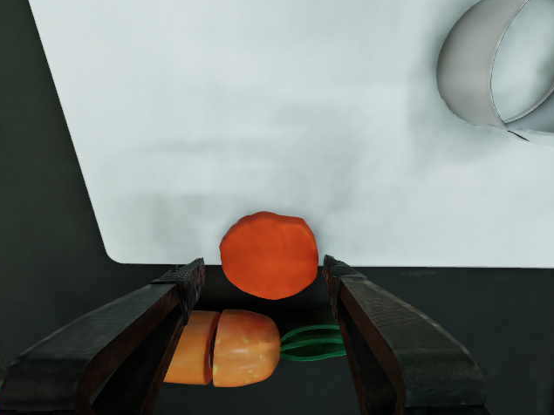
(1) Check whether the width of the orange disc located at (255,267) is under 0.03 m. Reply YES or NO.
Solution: NO
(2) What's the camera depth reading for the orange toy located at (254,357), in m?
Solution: About 0.147 m.
